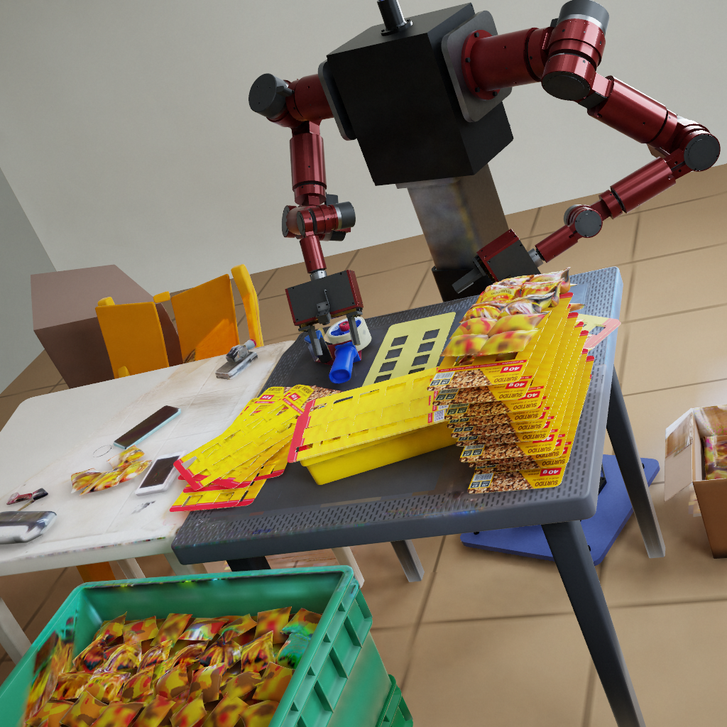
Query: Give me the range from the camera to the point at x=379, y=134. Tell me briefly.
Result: 2.38m.
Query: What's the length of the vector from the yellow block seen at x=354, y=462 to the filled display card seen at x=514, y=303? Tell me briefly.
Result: Close to 0.42m.
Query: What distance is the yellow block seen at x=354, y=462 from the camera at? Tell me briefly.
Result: 1.96m.
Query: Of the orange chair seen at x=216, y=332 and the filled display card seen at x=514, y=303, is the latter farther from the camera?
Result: No.
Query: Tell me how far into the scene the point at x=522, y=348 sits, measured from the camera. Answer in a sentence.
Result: It's about 1.69m away.
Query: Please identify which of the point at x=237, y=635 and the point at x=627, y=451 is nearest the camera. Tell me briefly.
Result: The point at x=237, y=635, I think.
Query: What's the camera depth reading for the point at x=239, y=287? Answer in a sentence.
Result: The camera is 2.82m from the point at x=239, y=287.
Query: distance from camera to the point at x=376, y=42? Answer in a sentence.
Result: That's 2.25m.
